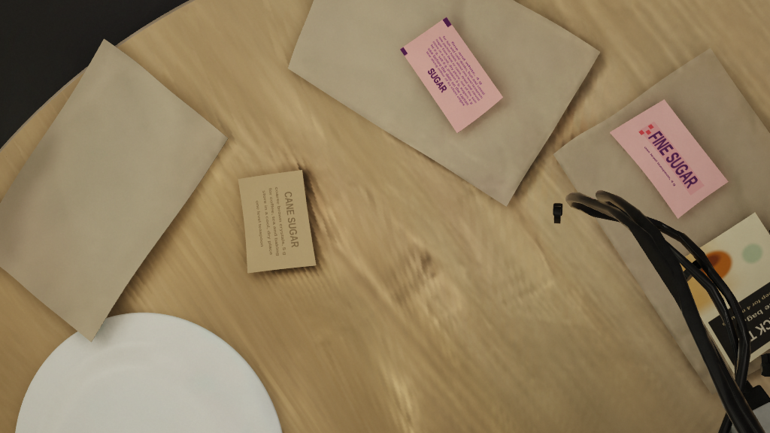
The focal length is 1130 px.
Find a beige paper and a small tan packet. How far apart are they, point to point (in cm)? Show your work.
Beige paper: at (98, 211), depth ≈ 73.3 cm
Small tan packet: at (289, 227), depth ≈ 69.8 cm
Offset in the image plane ≈ 12.7 cm
Depth offset = 73.3 - 69.8 = 3.5 cm
Total distance = sqrt(offset in the image plane^2 + depth offset^2) = sqrt(12.7^2 + 3.5^2) = 13.2 cm
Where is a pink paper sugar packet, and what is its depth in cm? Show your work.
Position in the image: (441, 55)
Edges: (422, 33), (480, 115)
Span in the image = sqrt((480 - 422)^2 + (115 - 33)^2) = 100 px
Actual span ≈ 6.1 cm
Depth = focal length * actual span / span in the image = 1130 * 6.1 / 100 = 68.9 cm
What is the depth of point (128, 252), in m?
0.72
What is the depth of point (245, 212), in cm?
70.6
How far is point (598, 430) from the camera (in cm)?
65.7
